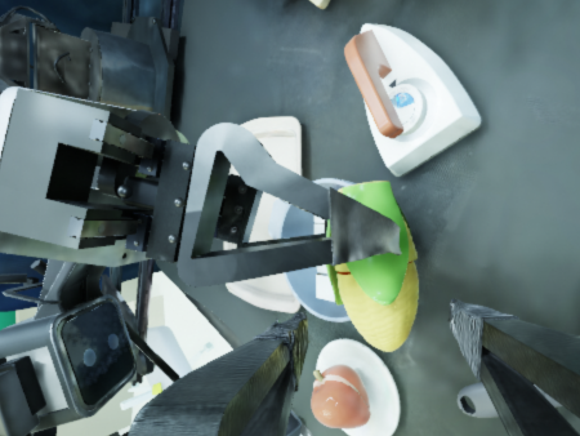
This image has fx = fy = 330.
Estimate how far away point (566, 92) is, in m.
0.207
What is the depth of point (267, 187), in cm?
11.2
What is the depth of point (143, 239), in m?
0.107
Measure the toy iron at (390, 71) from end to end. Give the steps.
Real span ≈ 12.3 cm
Opposite edges: (362, 26), (441, 152)
Span in the image = sqrt((441 - 362)^2 + (152 - 26)^2) = 149 px
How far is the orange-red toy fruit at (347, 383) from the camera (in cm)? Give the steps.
Real span ≈ 5.3 cm
Opposite edges: (314, 370), (367, 391)
Span in the image = sqrt((367 - 314)^2 + (391 - 370)^2) = 57 px
Depth = focal length * real span / span in the image = 330 * 5.3 / 57 = 30.7 cm
